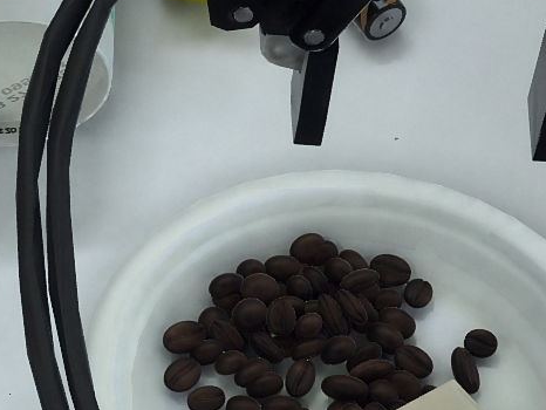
sensor-to-point at column 157, row 40 distance (centimeters) = 114.5
the point at column 445, row 12 depth estimate (centimeters) = 116.4
camera depth of the point at column 213, row 12 (centimeters) = 92.4
measured depth of the point at column 163, row 180 (centimeters) = 111.2
the point at column 394, row 76 range from camera (centimeters) = 114.6
